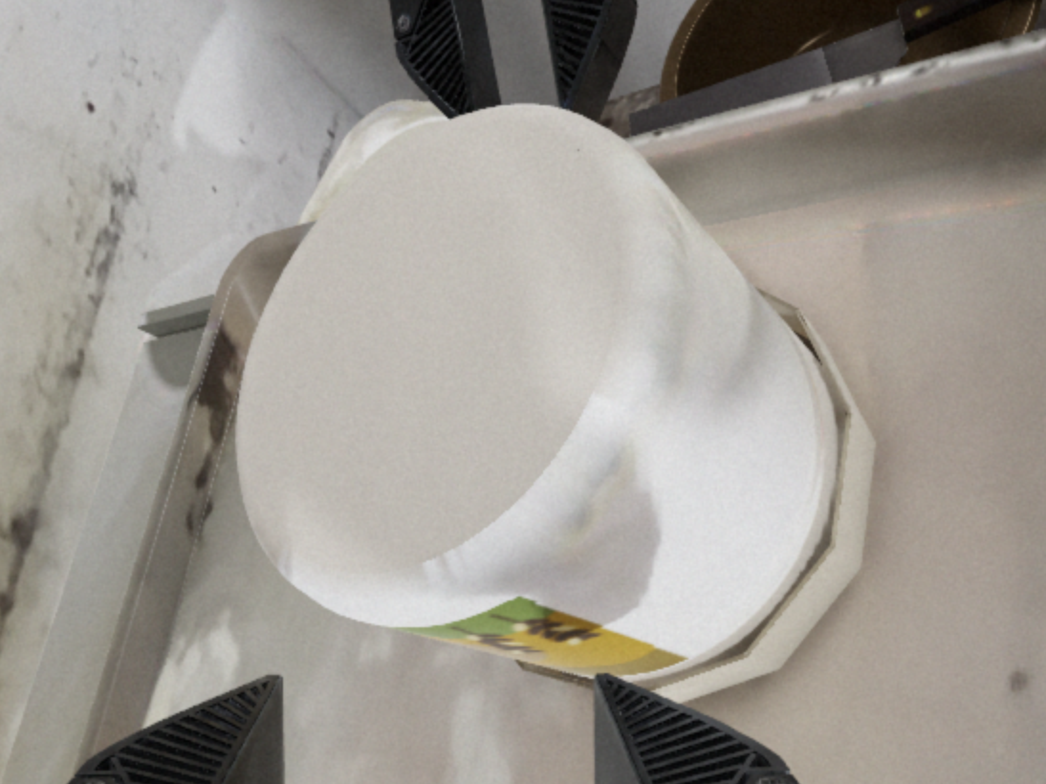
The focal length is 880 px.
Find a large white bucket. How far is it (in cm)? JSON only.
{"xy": [538, 503], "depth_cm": 18.6}
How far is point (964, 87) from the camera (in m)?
0.288
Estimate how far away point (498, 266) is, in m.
0.219
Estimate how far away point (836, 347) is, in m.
0.308
